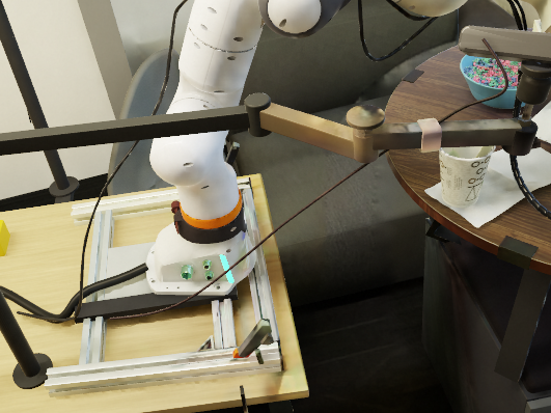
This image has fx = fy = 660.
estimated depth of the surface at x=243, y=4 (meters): 0.91
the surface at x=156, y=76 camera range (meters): 2.11
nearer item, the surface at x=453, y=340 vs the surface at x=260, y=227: surface at x=260, y=227
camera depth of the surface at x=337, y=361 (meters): 2.17
